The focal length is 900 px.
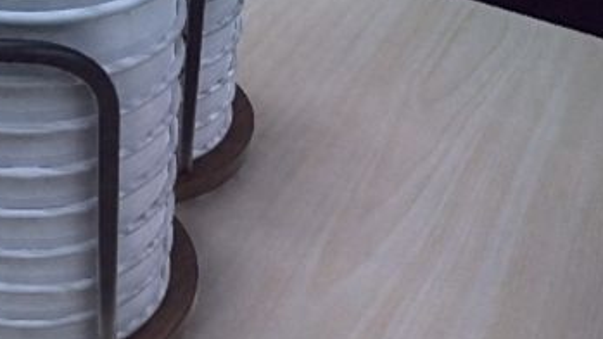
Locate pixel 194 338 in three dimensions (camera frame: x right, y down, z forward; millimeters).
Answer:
(-38, 60, 316)

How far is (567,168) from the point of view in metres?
0.429

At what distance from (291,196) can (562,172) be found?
0.133 m

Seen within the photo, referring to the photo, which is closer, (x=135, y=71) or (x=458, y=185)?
(x=135, y=71)

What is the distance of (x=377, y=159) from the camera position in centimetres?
41.3

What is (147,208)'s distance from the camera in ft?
0.909

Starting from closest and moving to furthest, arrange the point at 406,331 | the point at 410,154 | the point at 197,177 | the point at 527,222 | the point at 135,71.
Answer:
the point at 135,71 < the point at 406,331 < the point at 197,177 < the point at 527,222 < the point at 410,154

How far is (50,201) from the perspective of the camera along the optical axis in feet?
0.810

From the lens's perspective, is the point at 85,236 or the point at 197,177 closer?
the point at 85,236

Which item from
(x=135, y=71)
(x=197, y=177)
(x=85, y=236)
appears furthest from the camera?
(x=197, y=177)

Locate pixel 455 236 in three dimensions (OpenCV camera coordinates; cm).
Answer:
(6.4, 2.8, 37.9)

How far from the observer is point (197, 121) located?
0.366 m

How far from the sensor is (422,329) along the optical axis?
335 millimetres

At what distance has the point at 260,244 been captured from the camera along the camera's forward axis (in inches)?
14.10

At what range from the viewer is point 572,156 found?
17.22 inches

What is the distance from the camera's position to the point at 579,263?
0.377m

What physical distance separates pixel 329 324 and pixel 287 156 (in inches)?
3.92

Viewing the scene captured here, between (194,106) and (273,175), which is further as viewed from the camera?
(273,175)

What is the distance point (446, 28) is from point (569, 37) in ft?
0.241

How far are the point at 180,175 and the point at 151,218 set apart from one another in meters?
0.093

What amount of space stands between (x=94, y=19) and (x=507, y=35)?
354 millimetres

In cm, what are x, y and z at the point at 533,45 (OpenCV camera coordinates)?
(13.1, -7.0, 51.9)

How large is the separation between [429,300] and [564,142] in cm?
14.1
